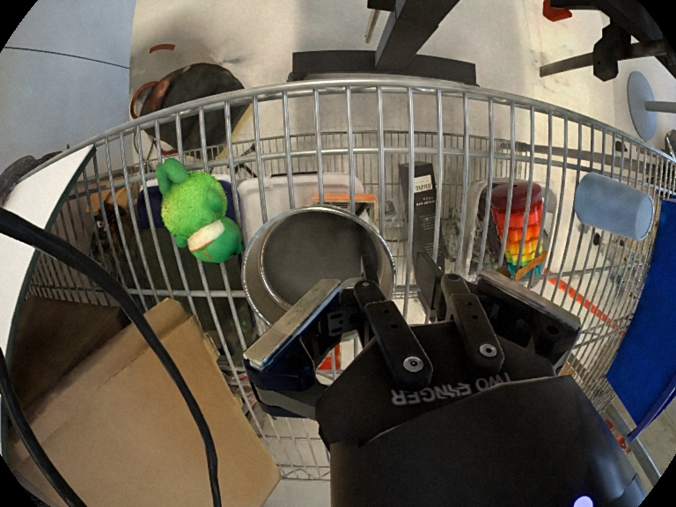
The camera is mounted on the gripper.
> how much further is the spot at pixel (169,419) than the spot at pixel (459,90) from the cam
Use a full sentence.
The depth of the spot at pixel (169,419) exceeds that of the spot at pixel (459,90) by 1.2 in.
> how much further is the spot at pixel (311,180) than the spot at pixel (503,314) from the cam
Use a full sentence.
The depth of the spot at pixel (311,180) exceeds that of the spot at pixel (503,314) by 18.0 in.
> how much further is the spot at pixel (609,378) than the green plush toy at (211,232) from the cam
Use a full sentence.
The depth of the spot at pixel (609,378) exceeds that of the green plush toy at (211,232) by 3.9 in.
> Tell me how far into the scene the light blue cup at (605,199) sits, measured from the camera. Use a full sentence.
The picture puts the light blue cup at (605,199) at a depth of 5.3 in.
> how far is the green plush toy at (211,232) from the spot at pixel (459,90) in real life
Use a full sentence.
The real-world distance between the spot at pixel (459,90) and the green plush toy at (211,232) is approximately 7.2 in.
